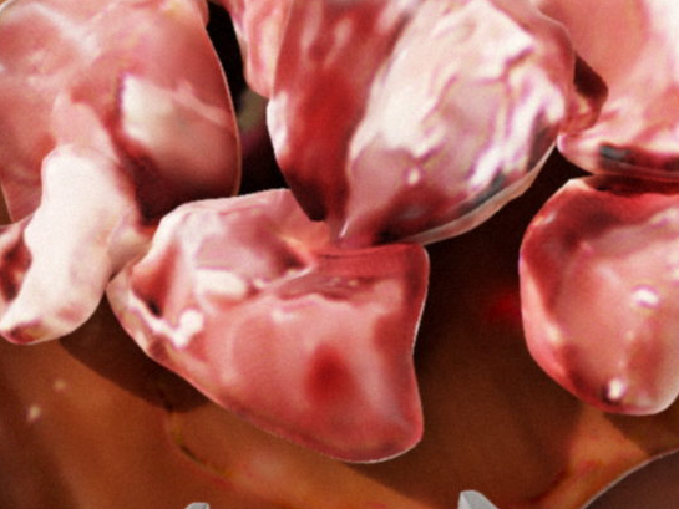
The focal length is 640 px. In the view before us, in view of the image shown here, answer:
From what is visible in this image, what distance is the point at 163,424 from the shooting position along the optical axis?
0.153m

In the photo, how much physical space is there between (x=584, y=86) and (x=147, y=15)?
0.088m

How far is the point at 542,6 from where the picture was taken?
0.125m

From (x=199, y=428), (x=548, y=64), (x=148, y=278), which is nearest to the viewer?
(x=548, y=64)

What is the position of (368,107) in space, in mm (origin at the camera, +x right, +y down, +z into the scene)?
(5, -28, 124)

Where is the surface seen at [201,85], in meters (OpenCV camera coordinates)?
(-0.030, -0.037, 0.142)

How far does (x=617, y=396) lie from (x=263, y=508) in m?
0.085

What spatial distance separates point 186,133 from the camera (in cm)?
14.2

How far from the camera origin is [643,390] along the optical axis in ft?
0.386

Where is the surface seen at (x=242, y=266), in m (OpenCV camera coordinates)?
(-0.020, 0.003, 0.130)

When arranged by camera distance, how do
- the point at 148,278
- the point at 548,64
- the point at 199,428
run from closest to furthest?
the point at 548,64 < the point at 148,278 < the point at 199,428

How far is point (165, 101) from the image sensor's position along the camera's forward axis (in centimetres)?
13.9

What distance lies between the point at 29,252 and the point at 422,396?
9.6 cm

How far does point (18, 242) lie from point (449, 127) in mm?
93

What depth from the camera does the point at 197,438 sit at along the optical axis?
0.153 meters

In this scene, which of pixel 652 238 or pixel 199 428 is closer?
pixel 652 238

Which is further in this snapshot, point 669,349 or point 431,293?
point 431,293

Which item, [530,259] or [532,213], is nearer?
[530,259]

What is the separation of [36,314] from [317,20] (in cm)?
7.9

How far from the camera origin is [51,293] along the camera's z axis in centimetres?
12.6

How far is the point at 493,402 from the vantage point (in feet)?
0.518

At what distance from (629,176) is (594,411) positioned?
62 mm

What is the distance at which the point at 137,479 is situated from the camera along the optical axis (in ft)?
0.497
